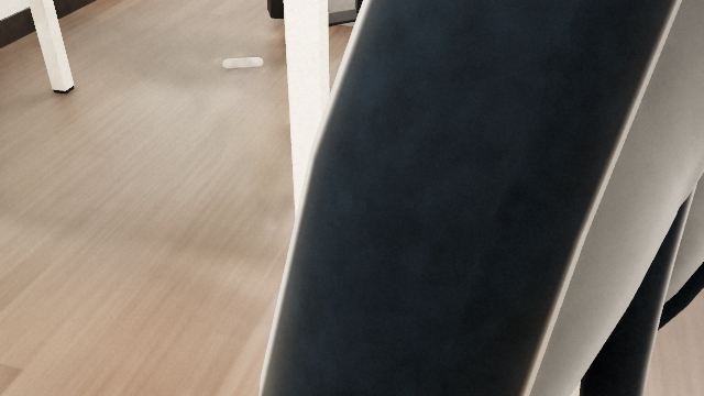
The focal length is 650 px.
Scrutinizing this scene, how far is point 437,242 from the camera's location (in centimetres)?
5.1

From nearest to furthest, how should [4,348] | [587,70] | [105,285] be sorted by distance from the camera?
[587,70], [4,348], [105,285]

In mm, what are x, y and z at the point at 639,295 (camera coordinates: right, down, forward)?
(164, 56, 371)

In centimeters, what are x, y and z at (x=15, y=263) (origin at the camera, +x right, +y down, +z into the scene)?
(-72.4, 14.1, 139.9)

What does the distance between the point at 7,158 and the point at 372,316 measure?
193.8 cm

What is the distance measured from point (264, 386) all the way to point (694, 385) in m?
1.288

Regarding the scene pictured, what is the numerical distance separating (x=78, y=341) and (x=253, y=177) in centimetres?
62.6

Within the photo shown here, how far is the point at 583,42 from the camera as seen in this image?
0.161 feet

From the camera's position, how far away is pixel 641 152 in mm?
137

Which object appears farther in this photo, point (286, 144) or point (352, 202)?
point (286, 144)

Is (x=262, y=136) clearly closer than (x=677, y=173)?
No

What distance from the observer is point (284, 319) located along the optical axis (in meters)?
0.061

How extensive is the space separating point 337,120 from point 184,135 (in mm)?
1880

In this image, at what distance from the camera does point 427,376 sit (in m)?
0.054

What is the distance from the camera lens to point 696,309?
130.9 cm

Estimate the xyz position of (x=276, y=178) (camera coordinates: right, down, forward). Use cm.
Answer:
(-19.6, -5.0, 168.6)

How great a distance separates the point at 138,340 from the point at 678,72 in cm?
122.0

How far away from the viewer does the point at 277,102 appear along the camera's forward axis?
204.6 cm

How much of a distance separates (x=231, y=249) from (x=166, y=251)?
0.467 ft

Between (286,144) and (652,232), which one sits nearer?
(652,232)

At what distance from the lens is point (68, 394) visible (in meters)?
1.119

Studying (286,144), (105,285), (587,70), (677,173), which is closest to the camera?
(587,70)

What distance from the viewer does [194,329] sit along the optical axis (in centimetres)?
124.7
